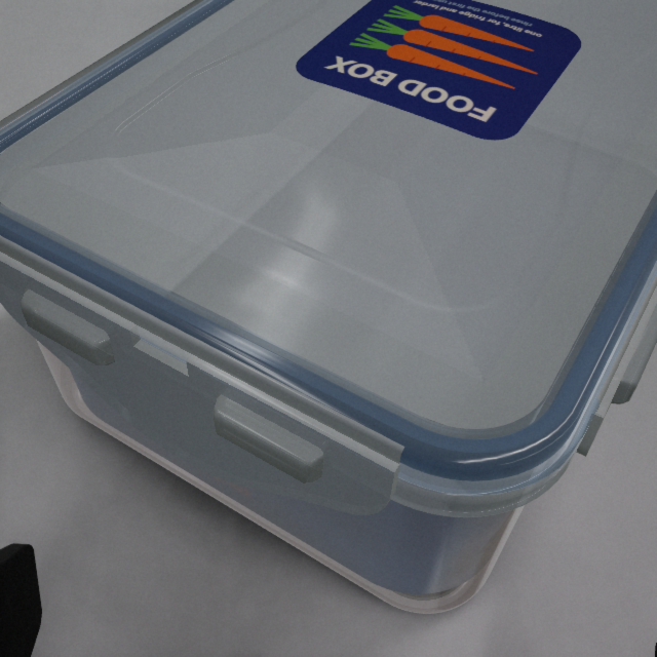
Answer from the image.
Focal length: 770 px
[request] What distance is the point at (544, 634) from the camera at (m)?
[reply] 0.156m
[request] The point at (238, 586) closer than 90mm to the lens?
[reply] nope
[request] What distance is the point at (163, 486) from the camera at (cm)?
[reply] 17.7cm
